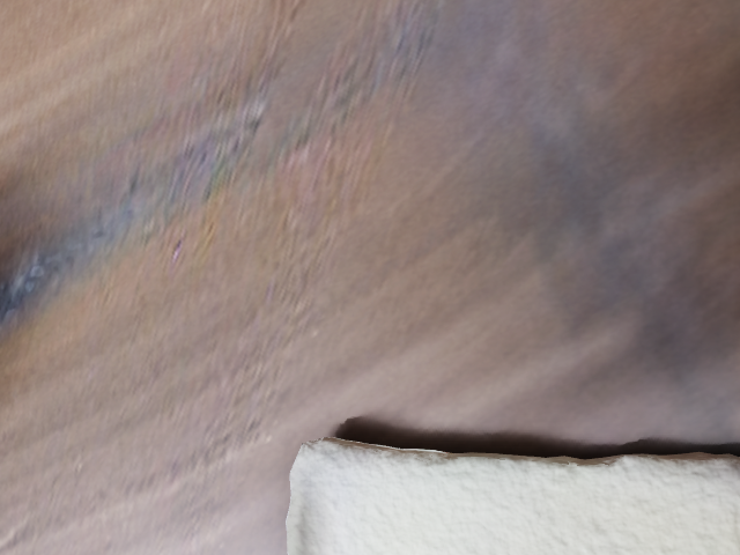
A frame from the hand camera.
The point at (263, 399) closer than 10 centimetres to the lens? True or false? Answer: False.
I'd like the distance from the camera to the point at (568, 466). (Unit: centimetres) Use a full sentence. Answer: The z-distance from the camera to the point at (568, 466) is 16.5 centimetres.
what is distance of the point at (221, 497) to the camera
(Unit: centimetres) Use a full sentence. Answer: The estimated depth of the point at (221, 497) from the camera is 20.1 centimetres.
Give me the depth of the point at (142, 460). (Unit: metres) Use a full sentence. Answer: Along the camera's viewing axis, the point at (142, 460) is 0.210 metres out.
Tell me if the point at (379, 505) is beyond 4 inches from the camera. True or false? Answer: True.
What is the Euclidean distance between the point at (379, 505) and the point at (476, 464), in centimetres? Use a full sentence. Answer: The distance from the point at (379, 505) to the point at (476, 464) is 2.3 centimetres.
